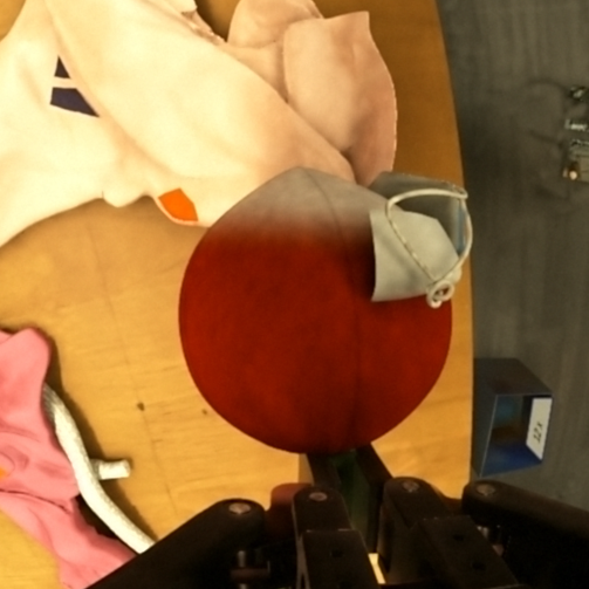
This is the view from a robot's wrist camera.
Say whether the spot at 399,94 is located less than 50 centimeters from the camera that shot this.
Yes

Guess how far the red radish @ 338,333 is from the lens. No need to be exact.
12 centimeters

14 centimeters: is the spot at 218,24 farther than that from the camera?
Yes

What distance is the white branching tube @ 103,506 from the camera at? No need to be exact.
33 centimeters

